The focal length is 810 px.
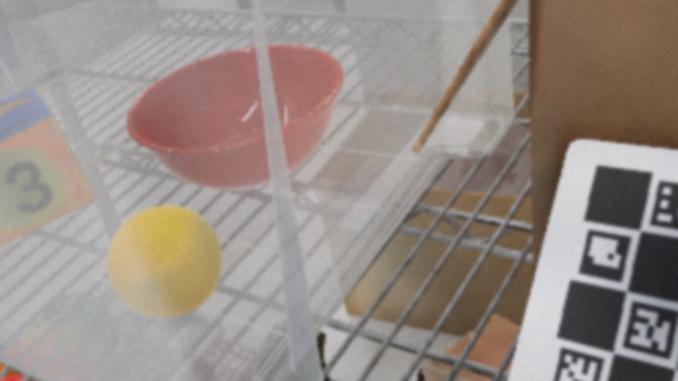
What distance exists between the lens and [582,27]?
300mm

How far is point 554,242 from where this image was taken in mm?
310

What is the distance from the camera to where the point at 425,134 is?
32.4 centimetres

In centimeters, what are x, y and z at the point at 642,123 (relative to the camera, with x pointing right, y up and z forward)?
(10.7, 2.5, 30.5)

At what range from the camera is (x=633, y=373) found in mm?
289

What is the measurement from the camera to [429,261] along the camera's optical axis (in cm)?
134.9

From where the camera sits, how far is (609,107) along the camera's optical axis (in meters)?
0.307

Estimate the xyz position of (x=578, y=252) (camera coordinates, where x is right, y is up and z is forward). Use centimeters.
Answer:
(8.5, -2.2, 30.5)

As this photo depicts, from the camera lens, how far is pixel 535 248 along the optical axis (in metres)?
0.342

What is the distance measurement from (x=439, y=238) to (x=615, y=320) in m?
0.242

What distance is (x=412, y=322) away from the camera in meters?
1.452

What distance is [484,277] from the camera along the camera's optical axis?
132.2 centimetres

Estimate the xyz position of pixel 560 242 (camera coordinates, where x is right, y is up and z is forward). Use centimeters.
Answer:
(7.9, -1.8, 30.9)

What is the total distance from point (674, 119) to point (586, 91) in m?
0.030
